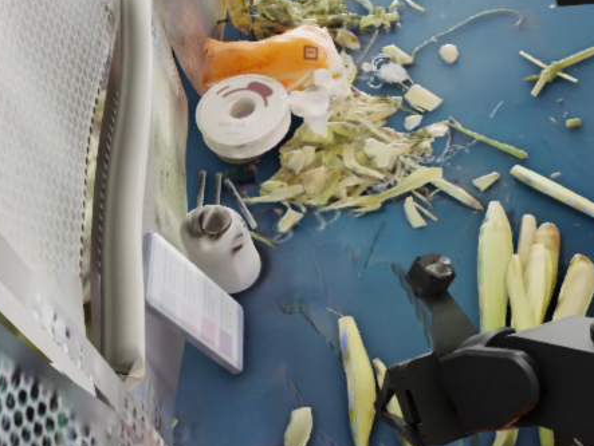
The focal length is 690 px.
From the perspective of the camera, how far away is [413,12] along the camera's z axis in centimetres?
98.8

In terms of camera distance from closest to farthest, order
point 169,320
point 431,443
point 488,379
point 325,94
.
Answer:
point 488,379 < point 431,443 < point 169,320 < point 325,94

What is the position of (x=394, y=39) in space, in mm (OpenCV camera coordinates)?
(128, -243, 962)

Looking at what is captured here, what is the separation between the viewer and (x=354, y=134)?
0.840 meters

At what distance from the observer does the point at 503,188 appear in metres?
0.796

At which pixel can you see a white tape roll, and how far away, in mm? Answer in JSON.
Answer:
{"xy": [262, 105], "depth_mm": 839}

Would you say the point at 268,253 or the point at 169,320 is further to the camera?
the point at 268,253

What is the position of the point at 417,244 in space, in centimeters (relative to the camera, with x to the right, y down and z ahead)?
(13.0, 2.4, 76.5)

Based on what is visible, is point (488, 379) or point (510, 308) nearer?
point (488, 379)

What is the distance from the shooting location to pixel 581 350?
407mm

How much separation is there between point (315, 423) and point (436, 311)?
194 mm

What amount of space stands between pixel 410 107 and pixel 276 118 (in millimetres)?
176

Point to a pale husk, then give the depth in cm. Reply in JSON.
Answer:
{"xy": [534, 180], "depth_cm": 78.0}

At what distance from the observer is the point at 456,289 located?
0.727 meters

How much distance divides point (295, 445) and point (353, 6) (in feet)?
2.098

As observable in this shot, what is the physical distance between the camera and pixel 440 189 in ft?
2.607

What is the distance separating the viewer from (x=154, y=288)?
0.594 metres

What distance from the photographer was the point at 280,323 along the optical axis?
0.726 meters

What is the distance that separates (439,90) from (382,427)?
44.5cm
